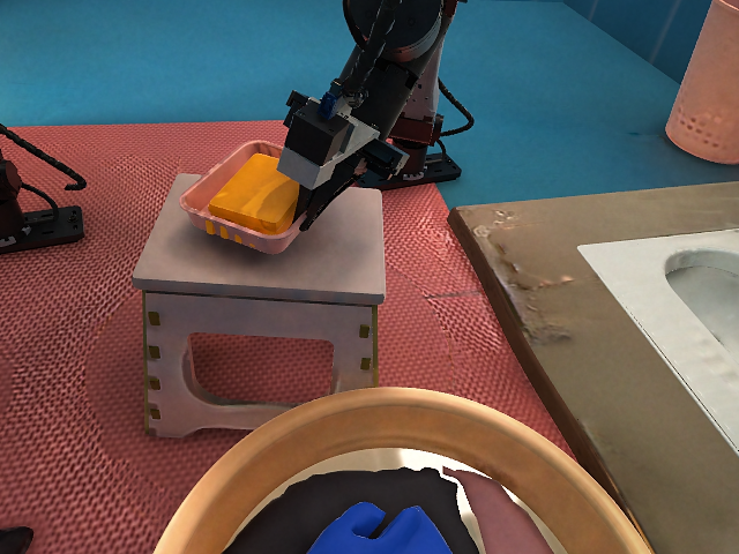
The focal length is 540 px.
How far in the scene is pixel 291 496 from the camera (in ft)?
1.50

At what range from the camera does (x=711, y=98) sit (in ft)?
3.49

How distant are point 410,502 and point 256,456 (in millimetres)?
140

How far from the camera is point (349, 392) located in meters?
0.48

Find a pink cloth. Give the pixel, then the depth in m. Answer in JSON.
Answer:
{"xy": [504, 528], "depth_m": 0.464}

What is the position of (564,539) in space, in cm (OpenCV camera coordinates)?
(16.5, 22.3, 46.3)

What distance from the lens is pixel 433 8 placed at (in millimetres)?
333

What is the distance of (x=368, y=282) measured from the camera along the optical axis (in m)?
0.47

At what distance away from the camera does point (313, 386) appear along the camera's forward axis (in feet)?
2.07

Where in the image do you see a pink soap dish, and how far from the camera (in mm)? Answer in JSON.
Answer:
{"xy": [196, 196], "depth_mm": 480}

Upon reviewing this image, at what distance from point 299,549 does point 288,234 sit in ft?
0.81

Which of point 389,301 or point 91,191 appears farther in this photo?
point 91,191

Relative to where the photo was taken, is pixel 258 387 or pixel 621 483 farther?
pixel 258 387

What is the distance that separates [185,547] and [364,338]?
0.696ft

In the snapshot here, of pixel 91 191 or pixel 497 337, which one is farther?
pixel 91 191

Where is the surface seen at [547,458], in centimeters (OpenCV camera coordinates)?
(15.0, 15.3, 45.9)

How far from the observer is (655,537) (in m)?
0.52

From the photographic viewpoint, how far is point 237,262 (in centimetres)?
46.8

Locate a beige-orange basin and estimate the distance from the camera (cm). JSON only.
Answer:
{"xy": [340, 435], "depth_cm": 49.2}

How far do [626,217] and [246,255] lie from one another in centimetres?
67.5
